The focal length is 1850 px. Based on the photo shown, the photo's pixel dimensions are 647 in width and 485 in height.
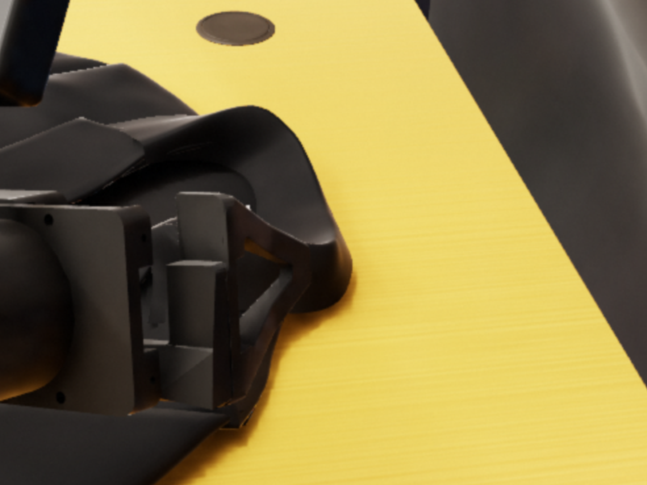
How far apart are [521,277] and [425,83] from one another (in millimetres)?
256

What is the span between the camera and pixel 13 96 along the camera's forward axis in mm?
576

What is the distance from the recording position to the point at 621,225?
5.555 ft

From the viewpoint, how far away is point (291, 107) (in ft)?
4.216

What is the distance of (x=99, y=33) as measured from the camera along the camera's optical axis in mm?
1373

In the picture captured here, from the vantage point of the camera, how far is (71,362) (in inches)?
23.25

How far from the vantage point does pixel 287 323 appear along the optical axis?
3.481 ft

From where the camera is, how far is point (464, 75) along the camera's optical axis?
1.938 metres

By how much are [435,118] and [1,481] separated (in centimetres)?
48.6

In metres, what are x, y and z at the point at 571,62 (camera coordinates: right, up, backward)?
(0.239, 0.174, -1.777)

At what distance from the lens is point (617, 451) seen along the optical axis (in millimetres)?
972

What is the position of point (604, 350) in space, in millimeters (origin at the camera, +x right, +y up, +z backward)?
(159, -61, -1049)

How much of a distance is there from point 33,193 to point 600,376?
1.586 feet

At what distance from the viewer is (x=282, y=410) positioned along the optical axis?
99.2 cm

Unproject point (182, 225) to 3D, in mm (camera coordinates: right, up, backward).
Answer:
(-45, 6, -594)

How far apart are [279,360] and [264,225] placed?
0.415m

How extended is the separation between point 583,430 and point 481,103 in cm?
96.1
